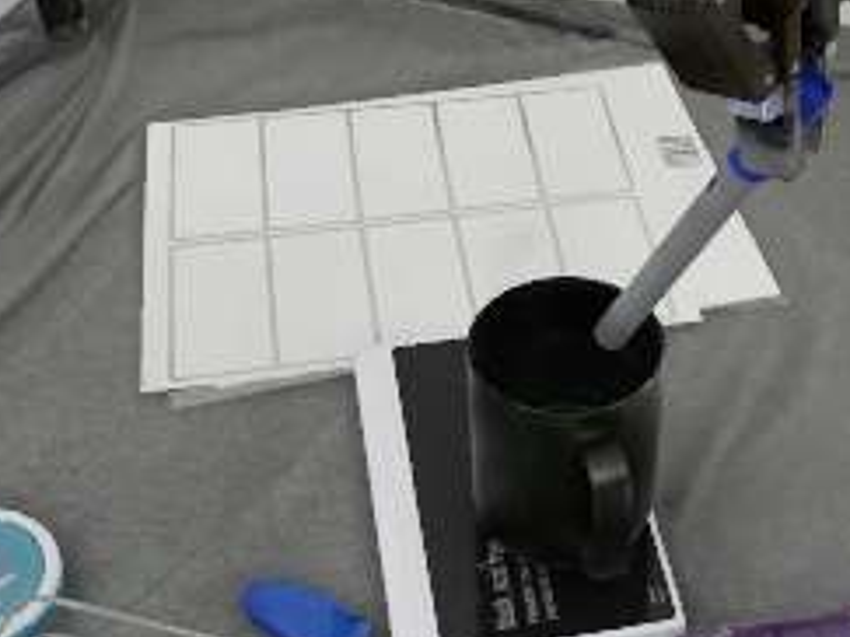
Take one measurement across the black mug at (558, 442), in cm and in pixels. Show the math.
True size ≈ 12.2 cm
Edge pixels: (549, 566), (572, 276)
Apparent size = √((572 - 549)² + (566 - 276)²) = 291 px
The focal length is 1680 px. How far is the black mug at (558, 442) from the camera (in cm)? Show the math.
Depth = focal length × true size / apparent size = 1680 × 12.2 / 291 = 70.4 cm
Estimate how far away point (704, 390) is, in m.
0.83
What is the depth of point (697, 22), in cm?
47.0
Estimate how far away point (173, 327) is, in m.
0.84
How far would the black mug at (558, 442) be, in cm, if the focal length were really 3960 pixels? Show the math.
Depth = focal length × true size / apparent size = 3960 × 12.2 / 291 = 166.0 cm
